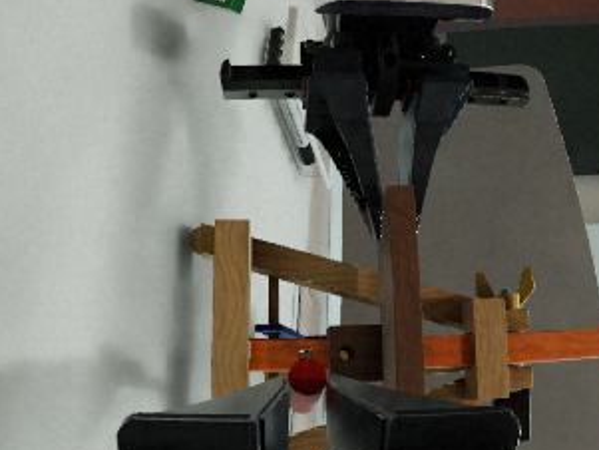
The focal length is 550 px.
Input: What's the extra depth of the orange wooden bar @ <518, 349> beyond the peg @ <307, 389>?
Output: 10.5 centimetres.
Input: I'd like to know which is nearer the camera: the dark brown wooden beam @ <375, 361> or the point at <452, 218>.
Output: The dark brown wooden beam @ <375, 361>.
Input: Where along the depth axis is the point at <221, 285>, counting from the camera?
Output: 26.9 centimetres.
Input: Estimate the distance that separates the orange wooden bar @ <518, 349> and the dark brown wooden beam @ <375, 361>.
Output: 7.9 centimetres.
Input: In this picture, how far from the camera is the point at <418, 357>?
Output: 23.2 centimetres.
Input: Straight-line distance, the point at <219, 313> to the peg @ <307, 389>?
Output: 10.9 centimetres.
Input: How much distance separates the camera from the point at <76, 409>?
Output: 18.8 centimetres.
Input: Which one is deeper in the image, the point at <54, 349> or the point at <219, 313>?
Output: The point at <219, 313>.
